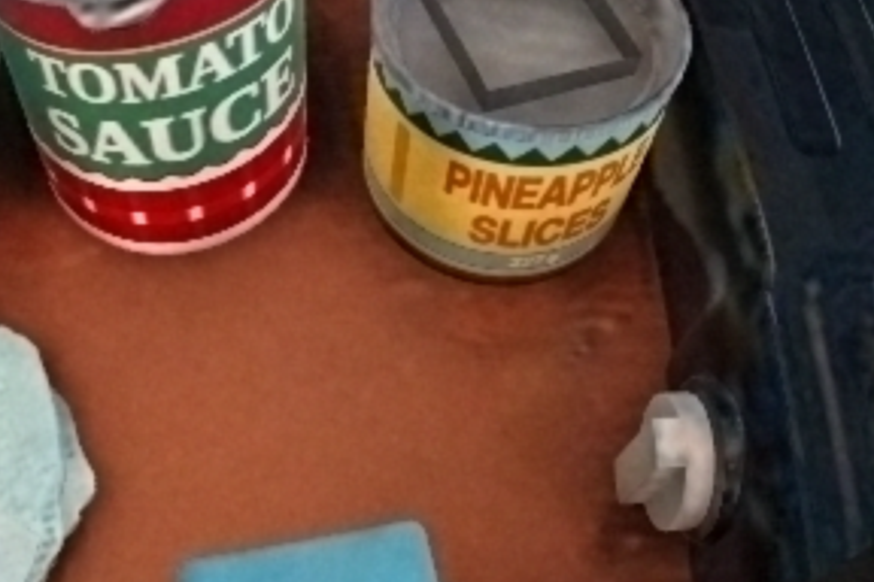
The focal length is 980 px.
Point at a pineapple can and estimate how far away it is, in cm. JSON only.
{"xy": [487, 213], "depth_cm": 20.4}
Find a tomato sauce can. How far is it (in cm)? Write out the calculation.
Pixel: (165, 171)
Endpoints: (27, 123), (306, 63)
Span in pixels = sqrt((306 - 27)^2 + (123 - 63)^2) = 285 px
Physical span: about 6.2 cm
Distance from the camera = focal length * physical span / span in pixels = 980 * 6.2 / 285 = 21.3 cm
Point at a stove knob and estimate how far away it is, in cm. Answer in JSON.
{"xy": [672, 456], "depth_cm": 17.2}
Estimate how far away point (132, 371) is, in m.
0.216
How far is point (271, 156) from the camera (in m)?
0.221
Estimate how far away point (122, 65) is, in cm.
17.7
